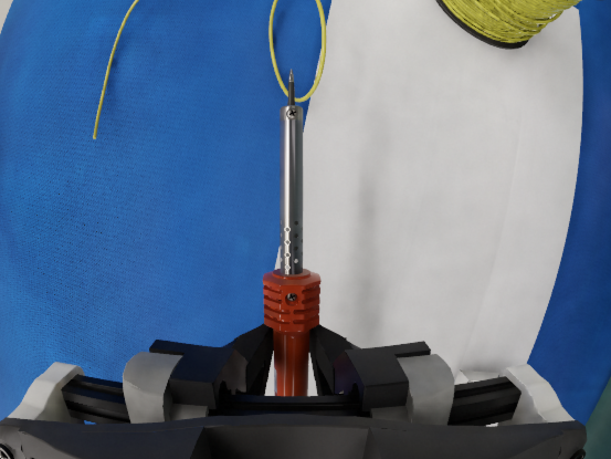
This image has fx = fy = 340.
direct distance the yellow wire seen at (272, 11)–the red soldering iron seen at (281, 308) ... 0.192 meters
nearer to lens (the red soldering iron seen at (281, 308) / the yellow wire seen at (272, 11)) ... the red soldering iron
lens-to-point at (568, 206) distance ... 0.215 meters
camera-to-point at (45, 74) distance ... 0.203 meters
